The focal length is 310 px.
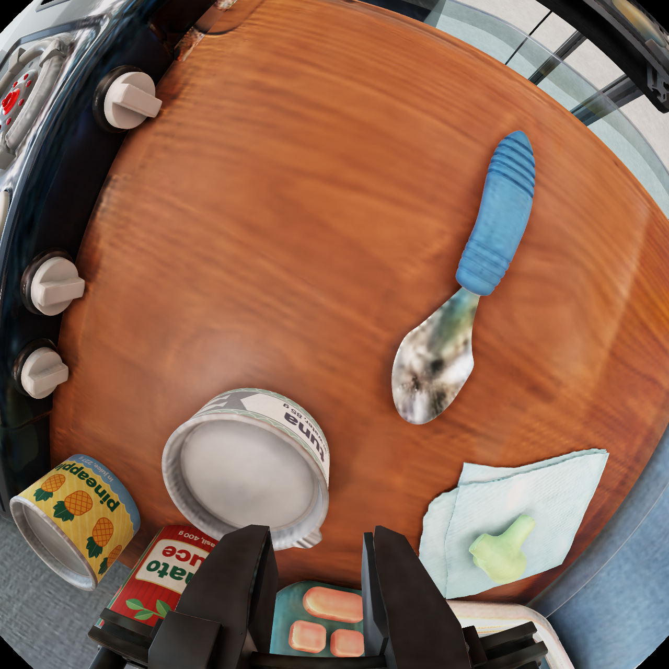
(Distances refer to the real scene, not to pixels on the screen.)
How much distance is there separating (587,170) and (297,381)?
0.586ft

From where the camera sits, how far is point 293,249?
0.116m

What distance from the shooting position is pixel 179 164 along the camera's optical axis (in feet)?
0.363

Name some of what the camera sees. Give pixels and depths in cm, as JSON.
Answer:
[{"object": "blue handled spoon", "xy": [427, 382], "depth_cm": 12.0}, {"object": "short grey tuna can", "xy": [240, 465], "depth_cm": 10.9}, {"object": "yellow pineapple can", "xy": [92, 505], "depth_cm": 11.0}]

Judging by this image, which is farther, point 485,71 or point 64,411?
point 64,411

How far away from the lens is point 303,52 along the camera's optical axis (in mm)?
101

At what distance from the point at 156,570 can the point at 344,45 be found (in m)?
0.266

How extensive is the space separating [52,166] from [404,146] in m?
0.149

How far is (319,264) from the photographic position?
117 mm

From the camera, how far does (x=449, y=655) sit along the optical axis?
3.1 centimetres

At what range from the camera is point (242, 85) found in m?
0.104

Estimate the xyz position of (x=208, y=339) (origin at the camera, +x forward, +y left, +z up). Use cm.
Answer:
(12.3, 5.3, -0.2)

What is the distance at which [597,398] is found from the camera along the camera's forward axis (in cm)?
12.4

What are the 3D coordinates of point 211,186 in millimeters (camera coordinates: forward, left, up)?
(112, 51, 62)

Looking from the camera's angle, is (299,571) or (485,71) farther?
(299,571)

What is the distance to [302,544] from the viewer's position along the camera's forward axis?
10.5cm

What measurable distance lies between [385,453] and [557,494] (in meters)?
0.112
